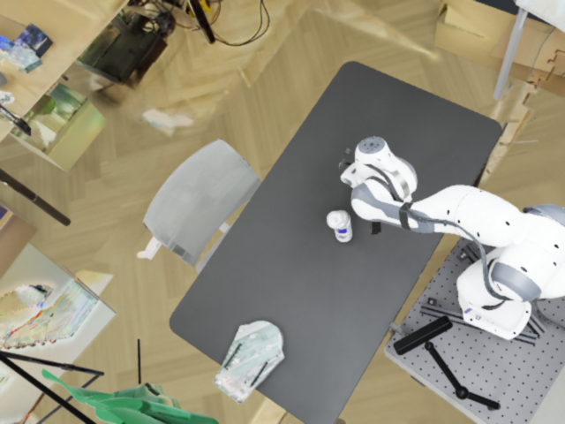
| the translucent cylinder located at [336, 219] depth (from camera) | 5.9 ft |
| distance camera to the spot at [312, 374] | 6.1 ft |
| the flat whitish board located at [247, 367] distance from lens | 6.1 ft |
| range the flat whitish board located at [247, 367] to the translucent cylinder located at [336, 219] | 1.9 ft |
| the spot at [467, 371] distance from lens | 5.8 ft |
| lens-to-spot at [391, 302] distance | 6.2 ft |
